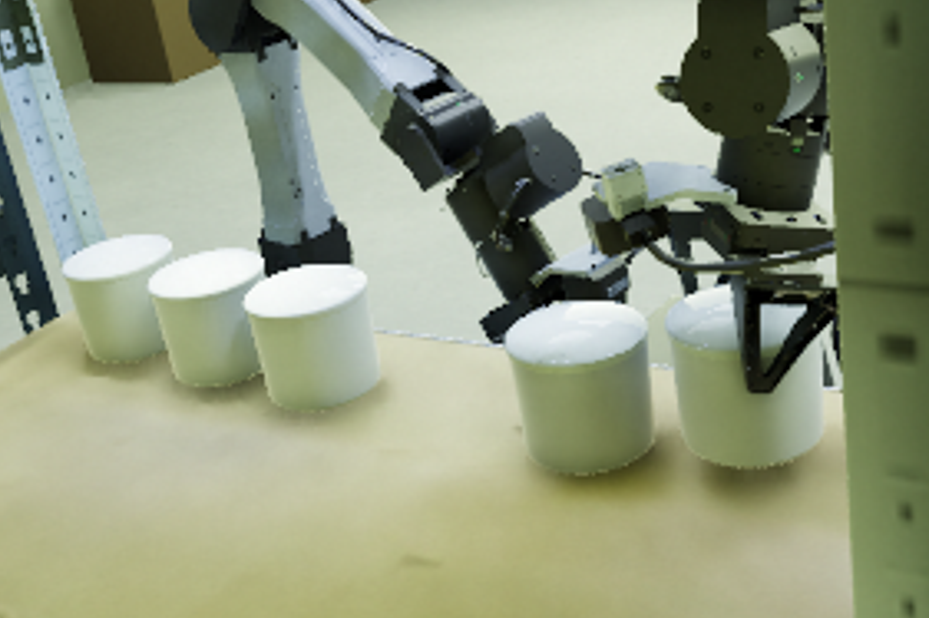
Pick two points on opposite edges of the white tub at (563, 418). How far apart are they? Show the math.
Physical size ≈ 8.5 cm
Edges: (522, 421), (654, 402)
Size in pixels = sqrt((654 - 522)^2 + (421 - 402)^2) = 133 px
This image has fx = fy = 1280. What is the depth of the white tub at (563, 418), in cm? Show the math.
Distance = focal length * physical size / size in pixels = 1280 * 8.5 / 133 = 81.8 cm
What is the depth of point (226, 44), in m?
1.179
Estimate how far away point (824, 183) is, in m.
2.589
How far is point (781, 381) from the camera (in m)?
0.734
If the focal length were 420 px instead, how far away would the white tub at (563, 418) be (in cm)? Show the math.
Distance = focal length * physical size / size in pixels = 420 * 8.5 / 133 = 26.8 cm
